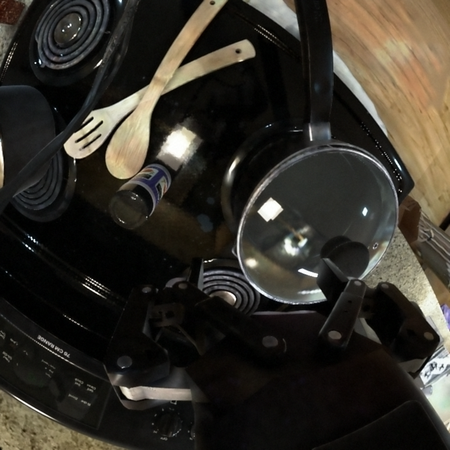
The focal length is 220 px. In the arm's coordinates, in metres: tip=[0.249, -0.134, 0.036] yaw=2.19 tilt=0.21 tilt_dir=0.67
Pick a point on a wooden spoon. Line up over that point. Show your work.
Wooden spoon: at (135, 132)
Spot straight below the gripper: (252, 228)
Error right in the image ≈ -0.147 m
Error up in the image ≈ 0.088 m
Image right, in the arm's axes = (cos(yaw), sin(yaw)) = (cos(2.19), sin(2.19)) = (-0.580, 0.814)
Image up, in the arm's axes = (-sin(yaw), cos(yaw)) = (-0.814, -0.580)
Move = error right · image right + error up · image up = -0.147 · (-0.580, 0.814) + 0.088 · (-0.814, -0.580) = (0.014, -0.171) m
Goal = tip + move = (0.249, -0.134) + (0.014, -0.171) = (0.263, -0.305) m
Distance to move = √(0.014² + (-0.171)²) = 0.172 m
Lined up to begin with (within 0.02 m)? 0.172 ≥ 0.02, so no
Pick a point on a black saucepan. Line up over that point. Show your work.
Black saucepan: at (314, 12)
Spot straight below the gripper: (252, 228)
Error right in the image ≈ 0.045 m
Error up in the image ≈ 0.215 m
Image right, in the arm's axes = (cos(yaw), sin(yaw)) = (cos(2.19), sin(2.19)) = (-0.580, 0.814)
Image up, in the arm's axes = (-sin(yaw), cos(yaw)) = (-0.814, -0.580)
Move = error right · image right + error up · image up = 0.045 · (-0.580, 0.814) + 0.215 · (-0.814, -0.580) = (-0.201, -0.088) m
Goal = tip + move = (0.249, -0.134) + (-0.201, -0.088) = (0.048, -0.222) m
Distance to move = √((-0.201)² + (-0.088)²) = 0.219 m
Lined up to begin with (within 0.02 m)? 0.219 ≥ 0.02, so no
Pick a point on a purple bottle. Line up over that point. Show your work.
Purple bottle: at (154, 182)
Spot straight below the gripper: (252, 228)
Error right in the image ≈ -0.108 m
Error up in the image ≈ 0.031 m
Image right, in the arm's axes = (cos(yaw), sin(yaw)) = (cos(2.19), sin(2.19)) = (-0.580, 0.814)
Image up, in the arm's axes = (-sin(yaw), cos(yaw)) = (-0.814, -0.580)
Move = error right · image right + error up · image up = -0.108 · (-0.580, 0.814) + 0.031 · (-0.814, -0.580) = (0.037, -0.106) m
Goal = tip + move = (0.249, -0.134) + (0.037, -0.106) = (0.286, -0.240) m
Distance to move = √(0.037² + (-0.106)²) = 0.112 m
Lined up to begin with (within 0.02 m)? 0.112 ≥ 0.02, so no
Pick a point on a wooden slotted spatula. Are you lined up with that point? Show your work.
Wooden slotted spatula: at (132, 102)
Spot straight below the gripper: (252, 228)
Error right in the image ≈ -0.150 m
Error up in the image ≈ 0.129 m
Image right, in the arm's axes = (cos(yaw), sin(yaw)) = (cos(2.19), sin(2.19)) = (-0.580, 0.814)
Image up, in the arm's axes = (-sin(yaw), cos(yaw)) = (-0.814, -0.580)
Move = error right · image right + error up · image up = -0.150 · (-0.580, 0.814) + 0.129 · (-0.814, -0.580) = (-0.018, -0.197) m
Goal = tip + move = (0.249, -0.134) + (-0.018, -0.197) = (0.231, -0.331) m
Distance to move = √((-0.018)² + (-0.197)²) = 0.198 m
Lined up (within 0.02 m)? 0.198 ≥ 0.02, so no
